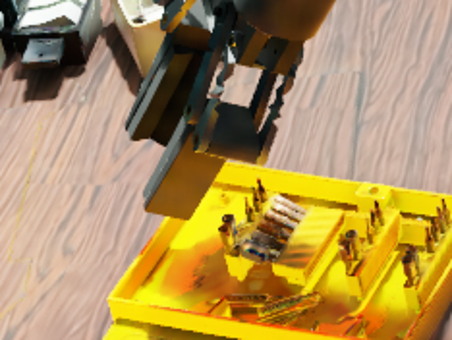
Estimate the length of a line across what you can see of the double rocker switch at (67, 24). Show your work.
Physical size ≈ 4.8 cm
Edges: (15, 24), (102, 24)
Apparent size = 102 - 15 = 87 px
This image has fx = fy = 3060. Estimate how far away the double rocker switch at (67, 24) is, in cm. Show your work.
Depth = focal length · physical size / apparent size = 3060 · 4.8 / 87 = 168.8 cm
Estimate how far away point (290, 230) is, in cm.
144.5
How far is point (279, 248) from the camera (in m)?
1.42
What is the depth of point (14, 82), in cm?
159.7
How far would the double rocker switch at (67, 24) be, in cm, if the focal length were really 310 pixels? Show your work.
Depth = focal length · physical size / apparent size = 310 · 4.8 / 87 = 17.1 cm
